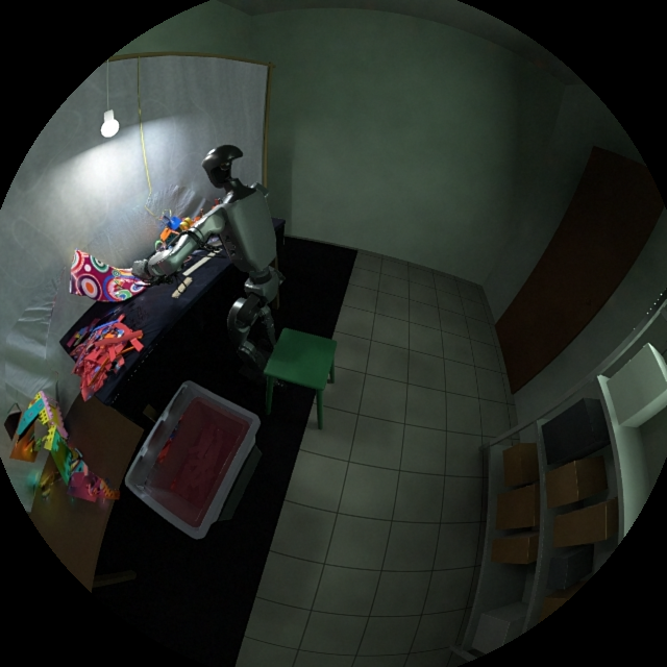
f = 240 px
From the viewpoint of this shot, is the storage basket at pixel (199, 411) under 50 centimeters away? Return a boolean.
False
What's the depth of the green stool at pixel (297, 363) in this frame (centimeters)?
108.0
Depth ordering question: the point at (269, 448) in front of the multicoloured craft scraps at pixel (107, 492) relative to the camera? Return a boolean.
False
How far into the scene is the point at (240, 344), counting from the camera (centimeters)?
112.3
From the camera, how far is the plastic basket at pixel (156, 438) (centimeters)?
71.8
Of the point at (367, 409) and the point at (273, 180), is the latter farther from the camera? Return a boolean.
True
